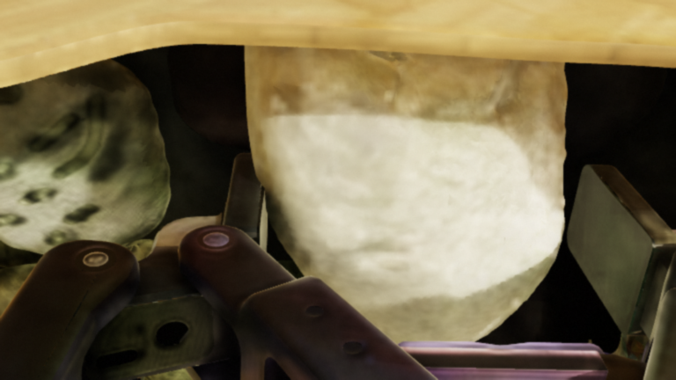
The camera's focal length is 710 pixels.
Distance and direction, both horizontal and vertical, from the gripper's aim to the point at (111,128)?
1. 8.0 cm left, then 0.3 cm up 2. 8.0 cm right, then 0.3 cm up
1

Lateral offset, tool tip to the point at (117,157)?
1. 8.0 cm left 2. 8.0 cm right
1

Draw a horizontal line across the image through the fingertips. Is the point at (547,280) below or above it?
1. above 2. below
2

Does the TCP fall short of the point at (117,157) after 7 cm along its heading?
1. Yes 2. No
2

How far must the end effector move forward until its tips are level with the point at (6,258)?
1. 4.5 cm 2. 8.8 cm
1

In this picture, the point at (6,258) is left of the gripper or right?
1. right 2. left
2

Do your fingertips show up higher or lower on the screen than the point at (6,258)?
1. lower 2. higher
2

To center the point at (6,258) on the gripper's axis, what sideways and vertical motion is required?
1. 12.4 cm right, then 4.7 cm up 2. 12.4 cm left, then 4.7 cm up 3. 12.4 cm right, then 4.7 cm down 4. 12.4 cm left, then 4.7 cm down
4

